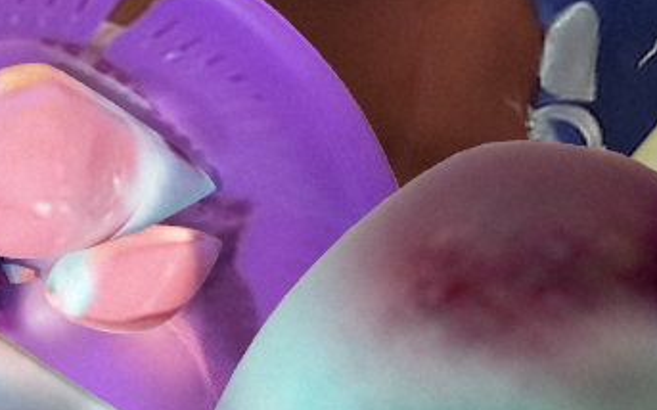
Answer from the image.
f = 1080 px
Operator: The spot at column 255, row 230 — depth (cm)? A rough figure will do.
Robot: 43 cm
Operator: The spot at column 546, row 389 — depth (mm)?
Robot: 73 mm
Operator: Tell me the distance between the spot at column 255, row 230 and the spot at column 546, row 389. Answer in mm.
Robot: 363 mm
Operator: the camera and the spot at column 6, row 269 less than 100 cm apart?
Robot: yes
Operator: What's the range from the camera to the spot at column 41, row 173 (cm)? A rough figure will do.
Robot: 37 cm
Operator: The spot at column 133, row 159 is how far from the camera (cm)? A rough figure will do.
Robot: 39 cm
